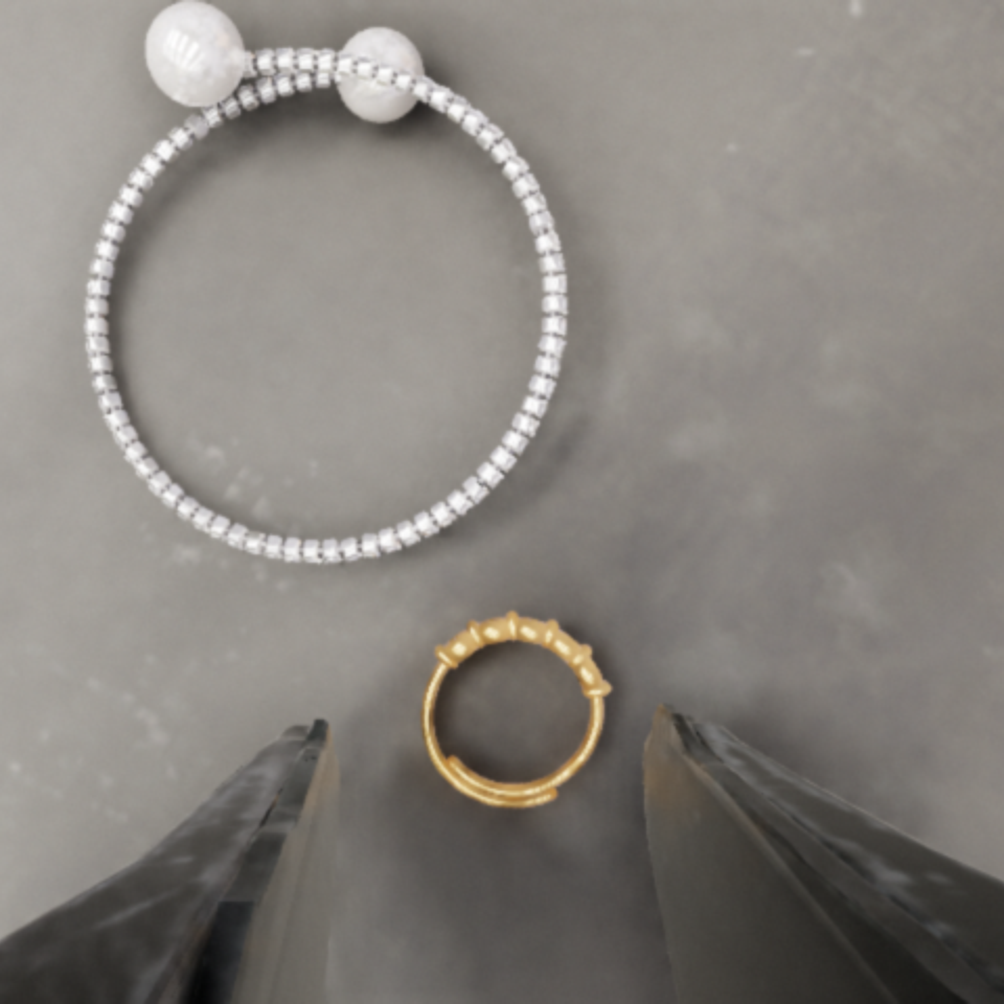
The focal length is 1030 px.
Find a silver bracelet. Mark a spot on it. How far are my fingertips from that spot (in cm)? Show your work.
Where the fingertips would meet: at (494, 686), depth ≈ 9.8 cm
Silver bracelet: at (212, 49), depth ≈ 11.0 cm
Forward = object depth − fingertip depth = 11.0 − 9.8 = 1.2 cm
Right of the fingertips ≈ -2.9 cm
Down from the fingertips ≈ -6.6 cm
Total distance = √(forward² + right² + down²) = √(1.2² + (-2.9)² + (-6.6)²) = 7.3 cm
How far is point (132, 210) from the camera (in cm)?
12.6
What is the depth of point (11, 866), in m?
0.12
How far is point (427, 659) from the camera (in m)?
0.12
